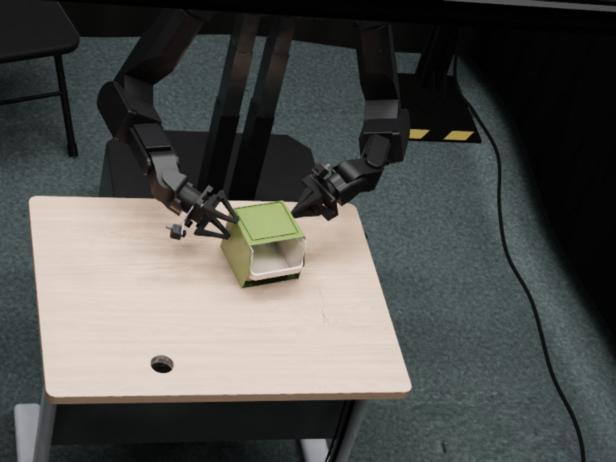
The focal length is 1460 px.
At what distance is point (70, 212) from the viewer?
3.396 meters

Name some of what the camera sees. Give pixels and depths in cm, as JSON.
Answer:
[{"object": "green box", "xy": [265, 229], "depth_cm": 330.7}]

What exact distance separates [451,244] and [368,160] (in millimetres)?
1148

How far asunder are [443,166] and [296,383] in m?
1.786

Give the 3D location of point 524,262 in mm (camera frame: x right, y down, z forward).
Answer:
(671, 98, 4544)

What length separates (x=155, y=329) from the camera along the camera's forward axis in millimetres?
3192

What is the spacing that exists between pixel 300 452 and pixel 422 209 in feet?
3.604

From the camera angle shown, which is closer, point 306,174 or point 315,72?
point 306,174

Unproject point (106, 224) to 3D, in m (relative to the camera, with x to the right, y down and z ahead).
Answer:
(-0.468, -0.014, 3.391)

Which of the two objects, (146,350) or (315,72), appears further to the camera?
(315,72)

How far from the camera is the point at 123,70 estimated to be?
137.39 inches

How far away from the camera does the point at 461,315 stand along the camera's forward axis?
14.160 feet

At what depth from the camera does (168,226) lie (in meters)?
3.253

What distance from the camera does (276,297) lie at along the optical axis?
3.340m

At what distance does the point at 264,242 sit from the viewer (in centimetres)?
327.6

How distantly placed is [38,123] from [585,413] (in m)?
1.866

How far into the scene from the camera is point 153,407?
3.327m

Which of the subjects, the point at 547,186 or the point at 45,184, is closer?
the point at 45,184
